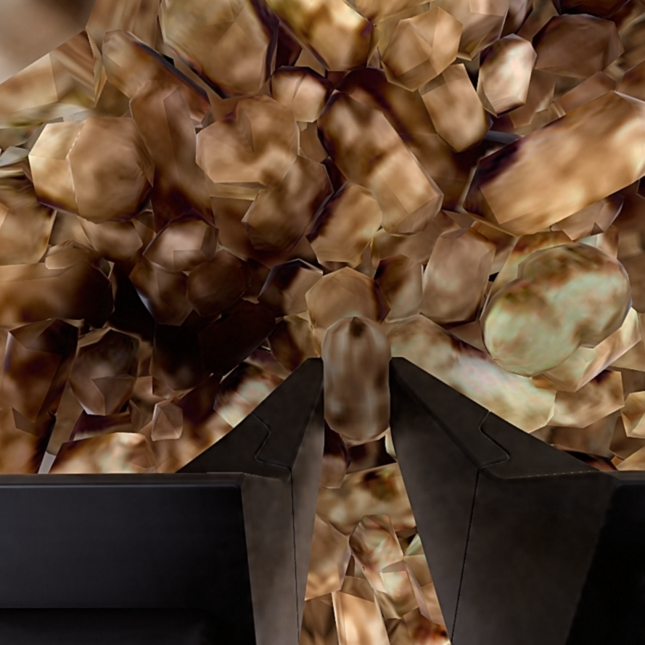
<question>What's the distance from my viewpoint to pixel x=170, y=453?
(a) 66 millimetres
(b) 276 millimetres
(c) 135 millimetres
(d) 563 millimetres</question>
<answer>(c)</answer>
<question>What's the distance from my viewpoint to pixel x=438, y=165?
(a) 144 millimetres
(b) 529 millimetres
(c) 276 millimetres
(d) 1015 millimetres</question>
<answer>(a)</answer>
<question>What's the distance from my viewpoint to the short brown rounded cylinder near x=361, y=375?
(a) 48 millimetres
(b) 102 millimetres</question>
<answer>(b)</answer>
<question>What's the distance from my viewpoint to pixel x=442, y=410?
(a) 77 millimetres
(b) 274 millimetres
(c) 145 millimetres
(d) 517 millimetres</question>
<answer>(a)</answer>
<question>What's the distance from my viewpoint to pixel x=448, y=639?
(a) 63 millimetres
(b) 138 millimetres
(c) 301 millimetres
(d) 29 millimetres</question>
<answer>(b)</answer>
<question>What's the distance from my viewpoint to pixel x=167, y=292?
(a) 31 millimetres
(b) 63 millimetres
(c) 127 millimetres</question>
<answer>(c)</answer>
